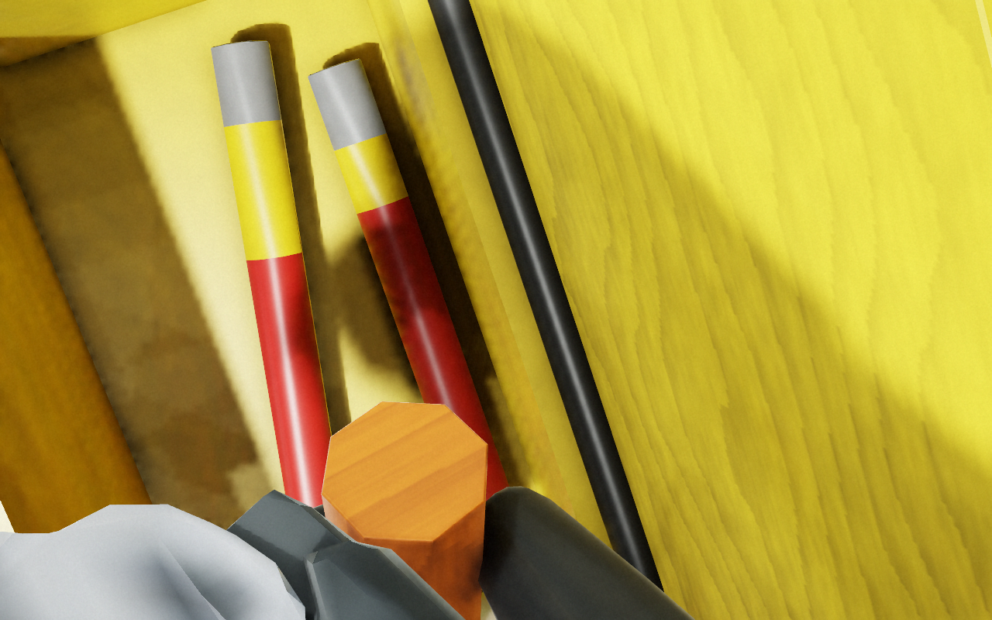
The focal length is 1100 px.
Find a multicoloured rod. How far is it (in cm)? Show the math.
Pixel: (242, 127)
Endpoints: (249, 278), (305, 269)
Size in the image = √((305 - 249)² + (278 - 269)²) = 57 px
Actual size ≈ 1.0 cm
Distance = focal length × actual size / size in the image = 1100 × 1.0 / 57 = 19.3 cm
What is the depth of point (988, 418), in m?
0.085
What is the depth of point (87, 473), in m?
0.185
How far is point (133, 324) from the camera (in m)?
0.210
